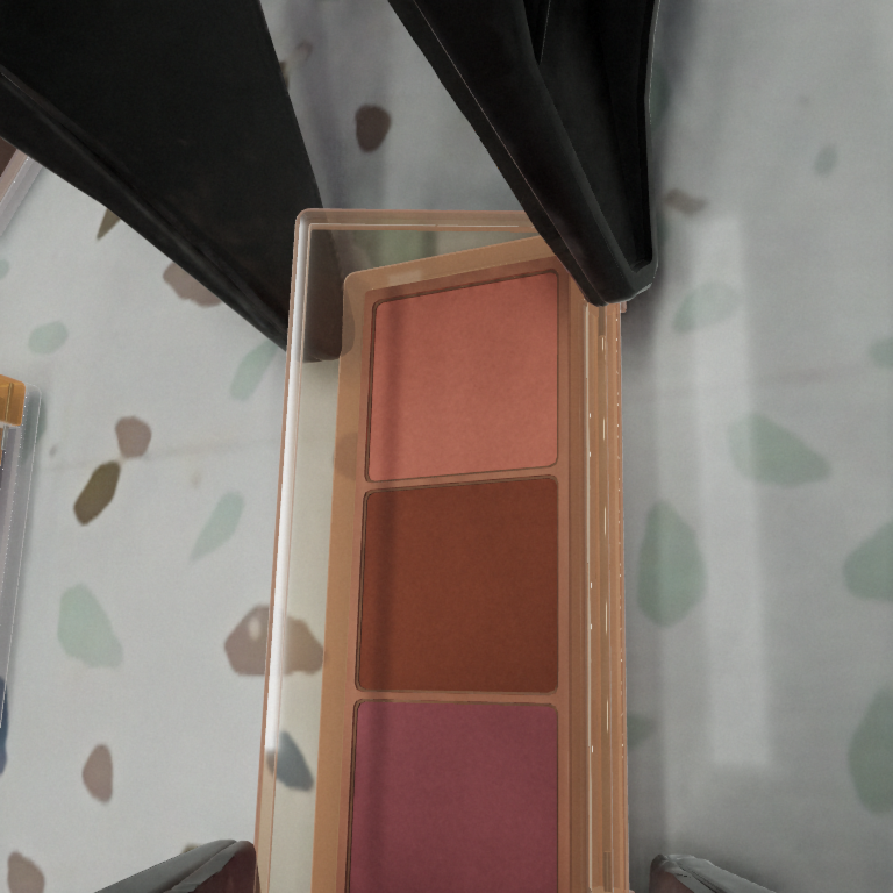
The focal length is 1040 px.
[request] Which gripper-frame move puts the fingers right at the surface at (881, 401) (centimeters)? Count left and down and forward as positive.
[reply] (-6, -4, +3)
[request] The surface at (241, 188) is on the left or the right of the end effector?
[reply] left
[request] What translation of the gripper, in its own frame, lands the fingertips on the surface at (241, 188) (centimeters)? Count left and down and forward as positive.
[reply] (+3, -6, +7)
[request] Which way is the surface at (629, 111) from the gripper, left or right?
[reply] right
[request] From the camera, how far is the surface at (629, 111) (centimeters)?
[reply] 14
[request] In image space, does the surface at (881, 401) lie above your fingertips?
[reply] yes
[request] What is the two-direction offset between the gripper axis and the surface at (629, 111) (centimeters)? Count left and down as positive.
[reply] (-2, -8)
